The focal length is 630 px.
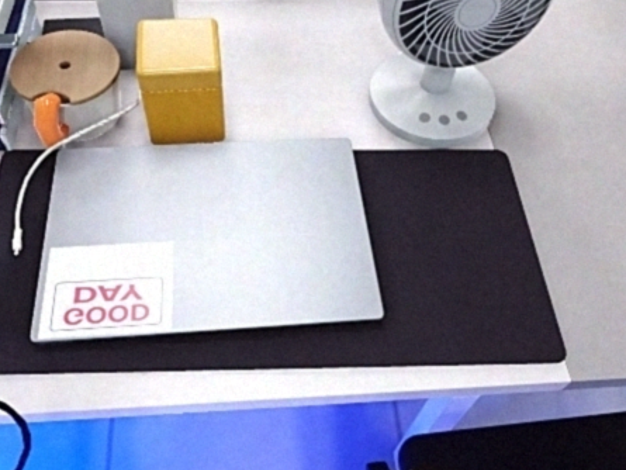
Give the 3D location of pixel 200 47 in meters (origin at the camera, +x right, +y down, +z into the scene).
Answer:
(-0.123, -0.203, 0.676)

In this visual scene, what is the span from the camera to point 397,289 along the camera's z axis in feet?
2.15

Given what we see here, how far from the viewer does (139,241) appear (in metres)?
0.65

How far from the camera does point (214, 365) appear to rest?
595 mm

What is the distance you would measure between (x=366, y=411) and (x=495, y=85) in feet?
2.56

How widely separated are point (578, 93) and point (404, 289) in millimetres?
402

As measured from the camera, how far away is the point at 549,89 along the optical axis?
0.85 m

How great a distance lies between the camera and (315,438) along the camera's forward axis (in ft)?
4.30

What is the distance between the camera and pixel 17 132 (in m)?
0.74

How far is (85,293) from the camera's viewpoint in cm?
61.2

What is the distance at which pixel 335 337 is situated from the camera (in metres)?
0.62

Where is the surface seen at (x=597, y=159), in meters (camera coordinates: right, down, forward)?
(0.346, -0.092, 0.782)
